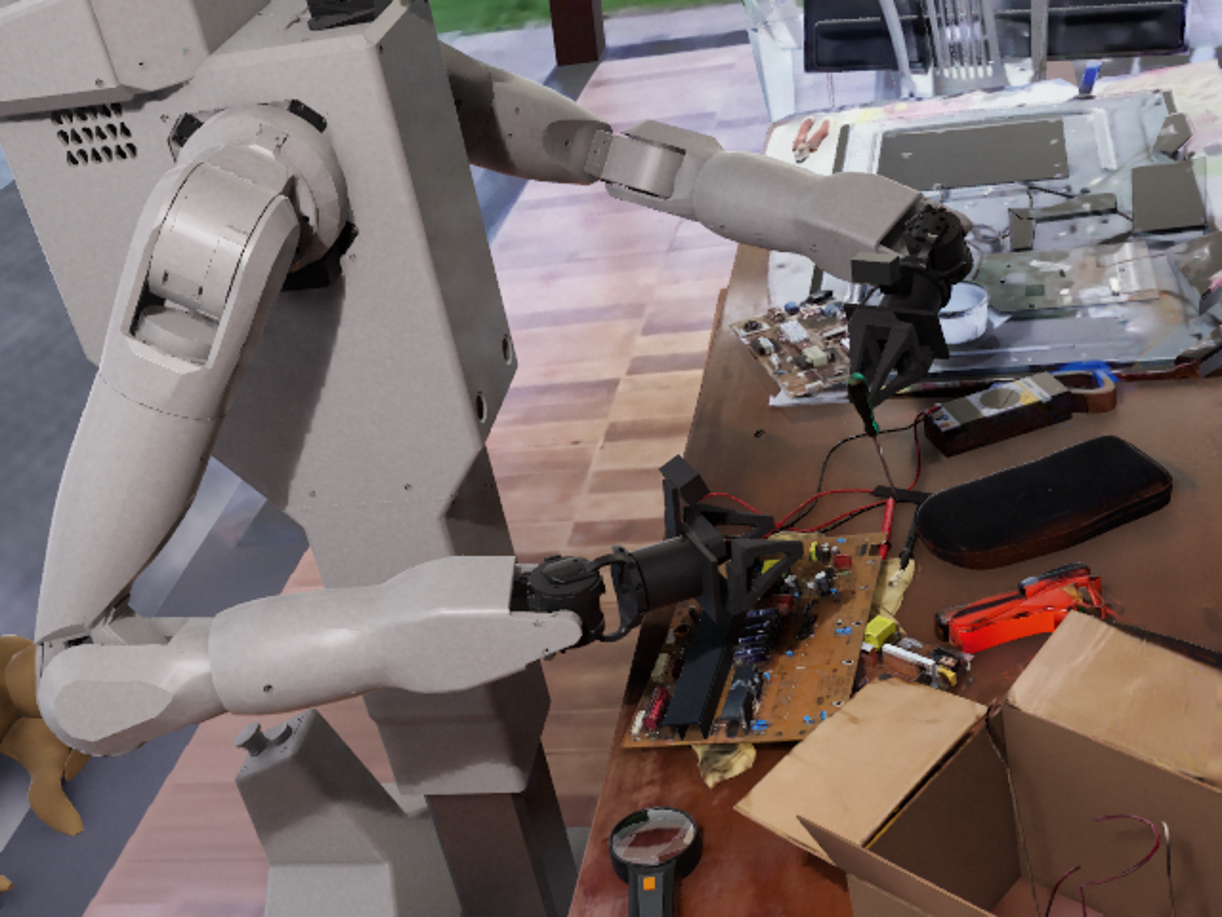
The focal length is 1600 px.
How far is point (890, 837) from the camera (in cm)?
117.8
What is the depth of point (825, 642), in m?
1.613
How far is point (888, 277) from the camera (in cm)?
157.0
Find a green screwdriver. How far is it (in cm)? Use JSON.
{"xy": [871, 430], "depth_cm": 162.3}
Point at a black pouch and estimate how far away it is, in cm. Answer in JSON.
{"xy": [972, 511], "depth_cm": 174.6}
